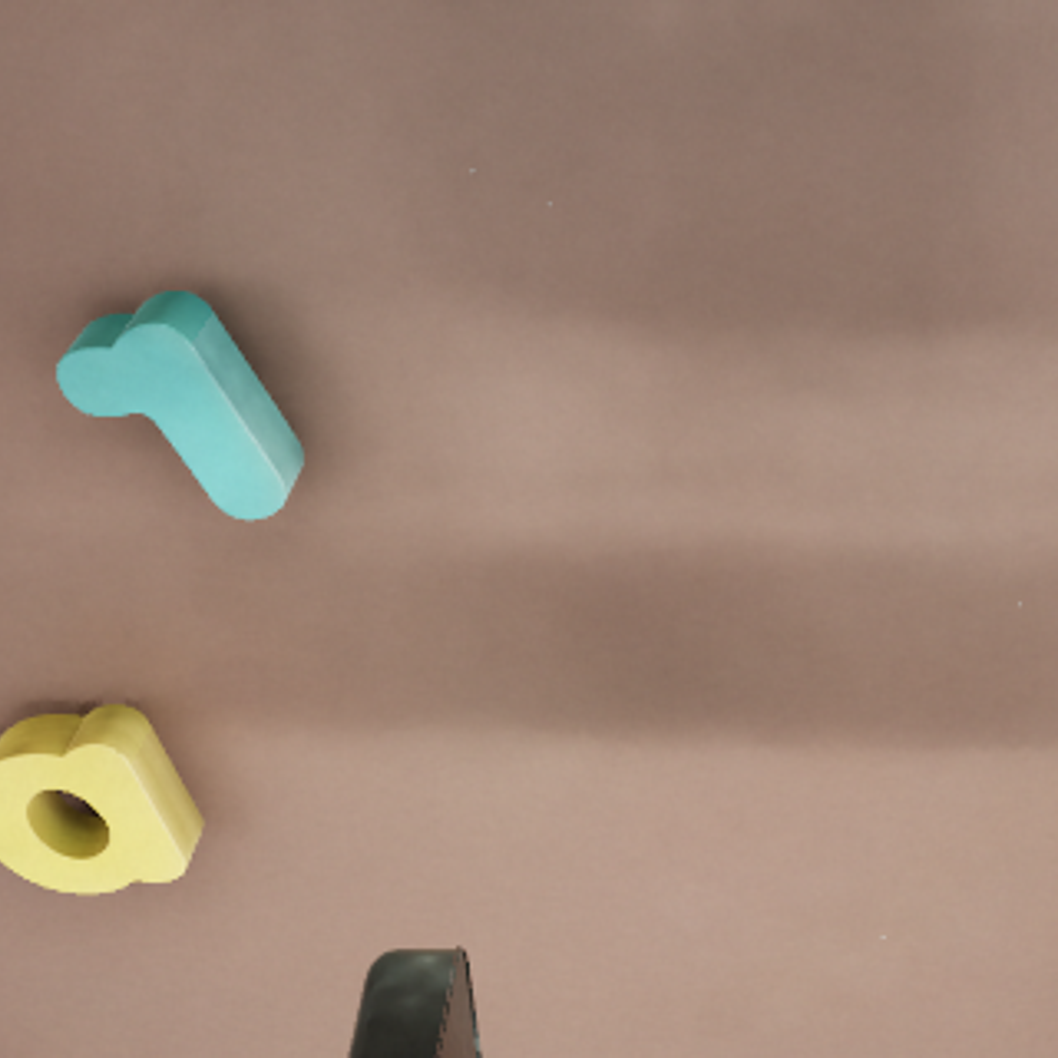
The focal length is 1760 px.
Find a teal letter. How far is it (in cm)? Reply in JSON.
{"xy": [239, 444], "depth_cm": 19.2}
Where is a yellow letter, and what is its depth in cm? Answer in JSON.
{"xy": [28, 824], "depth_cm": 22.6}
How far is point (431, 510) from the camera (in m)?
0.21
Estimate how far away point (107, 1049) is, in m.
0.26
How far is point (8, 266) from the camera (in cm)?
19.0
